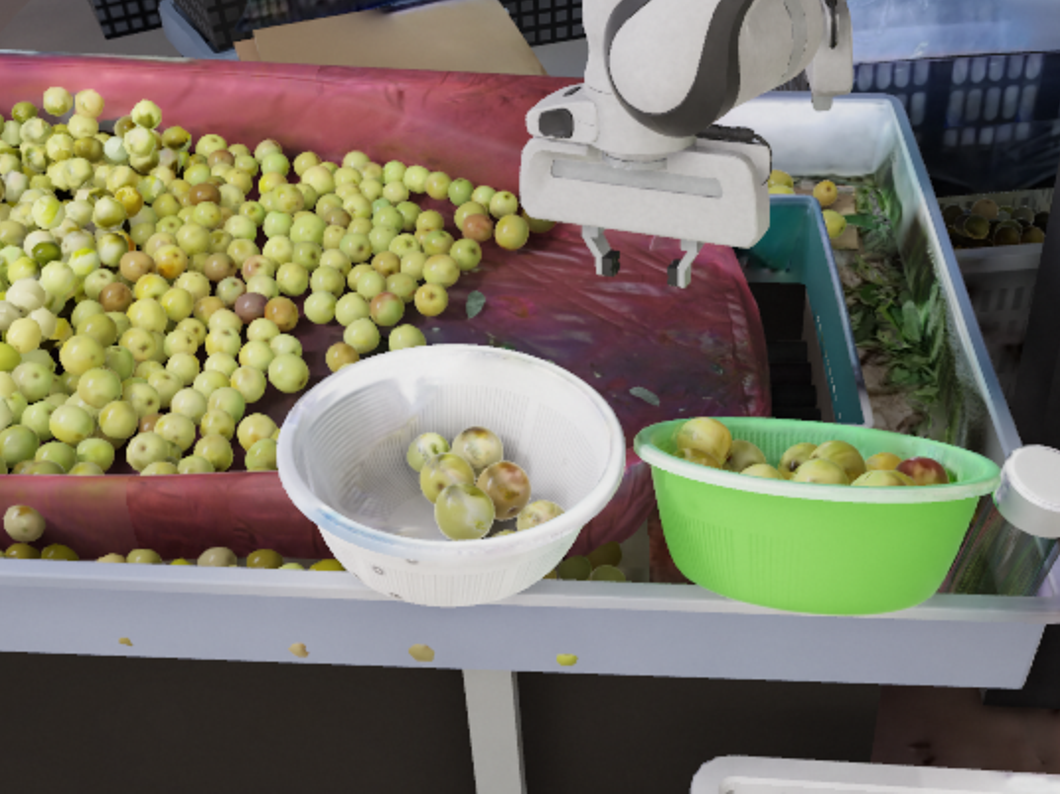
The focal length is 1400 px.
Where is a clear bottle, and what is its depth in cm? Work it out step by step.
Location: (1025, 555)
Opposite edges: (965, 541), (1043, 582)
Size in the image = √((1043 − 965)² + (582 − 541)²) = 88 px
True size ≈ 6.2 cm
Depth = focal length × true size ÷ size in the image = 1400 × 6.2 ÷ 88 = 98.6 cm
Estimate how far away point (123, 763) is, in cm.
130.7
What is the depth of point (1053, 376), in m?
1.579
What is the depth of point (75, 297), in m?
1.396
